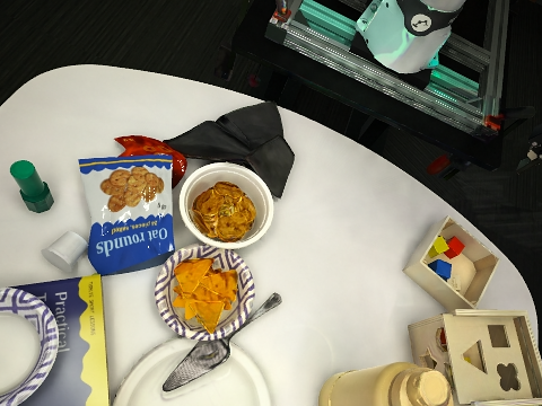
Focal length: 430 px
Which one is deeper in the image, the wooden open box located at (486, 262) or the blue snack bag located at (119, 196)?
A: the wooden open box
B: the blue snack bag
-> A
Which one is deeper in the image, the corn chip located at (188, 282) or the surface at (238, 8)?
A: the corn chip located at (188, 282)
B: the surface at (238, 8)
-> B
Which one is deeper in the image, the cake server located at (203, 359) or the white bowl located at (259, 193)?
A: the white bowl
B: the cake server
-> A
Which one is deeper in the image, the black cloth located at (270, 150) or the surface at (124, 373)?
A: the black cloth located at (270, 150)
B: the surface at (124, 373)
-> A
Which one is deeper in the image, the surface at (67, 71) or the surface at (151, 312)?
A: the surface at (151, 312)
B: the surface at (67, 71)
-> B
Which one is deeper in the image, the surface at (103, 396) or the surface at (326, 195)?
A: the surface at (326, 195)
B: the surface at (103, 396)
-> A
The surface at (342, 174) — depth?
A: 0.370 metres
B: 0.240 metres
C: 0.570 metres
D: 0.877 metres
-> D
